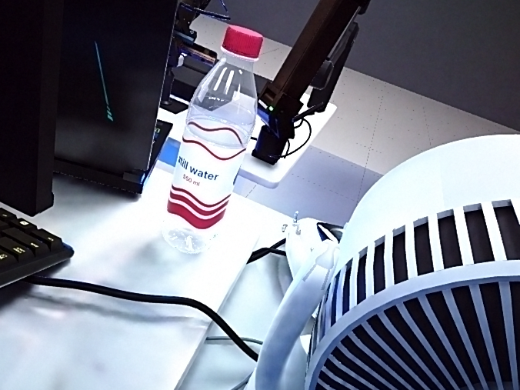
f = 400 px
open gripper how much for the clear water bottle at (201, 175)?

62 mm

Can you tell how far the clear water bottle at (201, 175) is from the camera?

384 mm

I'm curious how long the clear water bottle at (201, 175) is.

201 mm

